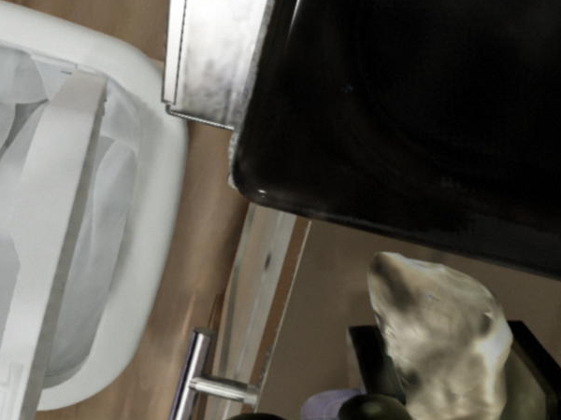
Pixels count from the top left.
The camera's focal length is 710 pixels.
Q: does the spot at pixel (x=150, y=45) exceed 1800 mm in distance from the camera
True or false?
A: false
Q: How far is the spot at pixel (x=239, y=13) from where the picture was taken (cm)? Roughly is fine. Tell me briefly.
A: The distance from the camera to the spot at pixel (x=239, y=13) is 26 cm.
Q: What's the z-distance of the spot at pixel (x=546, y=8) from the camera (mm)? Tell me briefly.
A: The spot at pixel (x=546, y=8) appears at a camera distance of 203 mm.
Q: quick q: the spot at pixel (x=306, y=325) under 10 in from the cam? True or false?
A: true
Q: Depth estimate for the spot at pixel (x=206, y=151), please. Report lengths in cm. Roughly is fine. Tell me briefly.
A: The distance from the camera to the spot at pixel (x=206, y=151) is 113 cm.
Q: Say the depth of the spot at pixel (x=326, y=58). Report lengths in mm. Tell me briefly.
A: The z-distance from the camera to the spot at pixel (x=326, y=58) is 200 mm.
